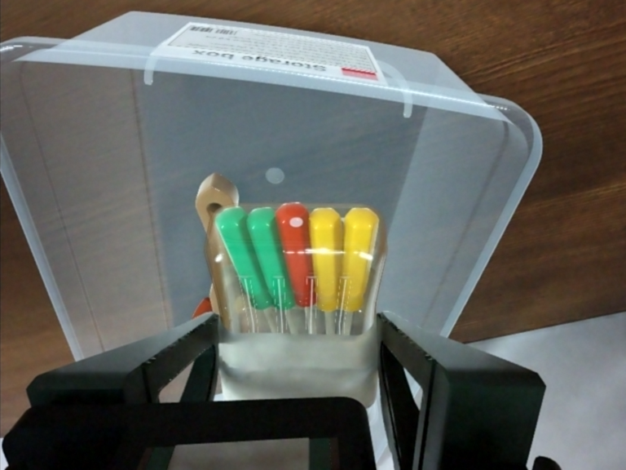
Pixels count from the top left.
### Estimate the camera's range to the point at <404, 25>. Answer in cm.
Its depth is about 20.9 centimetres.

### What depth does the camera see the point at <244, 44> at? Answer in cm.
Estimated at 16.2 centimetres.

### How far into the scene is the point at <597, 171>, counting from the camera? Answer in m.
I'd estimate 0.265 metres.

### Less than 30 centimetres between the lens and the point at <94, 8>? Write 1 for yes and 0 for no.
1

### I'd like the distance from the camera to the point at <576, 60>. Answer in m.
Maybe 0.221 metres.

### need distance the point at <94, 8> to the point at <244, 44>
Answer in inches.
Roughly 3.8 inches in a straight line.

